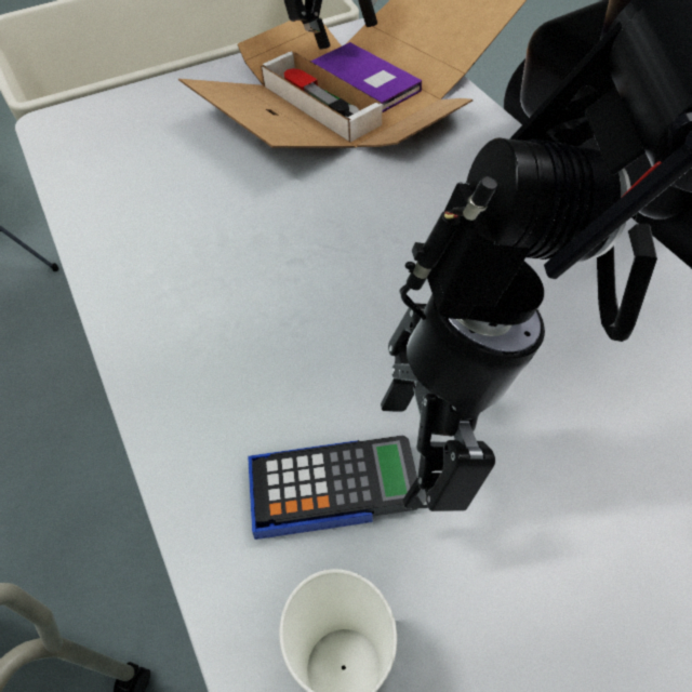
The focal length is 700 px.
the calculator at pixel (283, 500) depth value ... 57 cm
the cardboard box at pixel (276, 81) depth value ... 97 cm
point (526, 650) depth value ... 51 cm
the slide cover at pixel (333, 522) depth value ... 57 cm
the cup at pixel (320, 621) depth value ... 50 cm
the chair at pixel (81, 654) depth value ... 96 cm
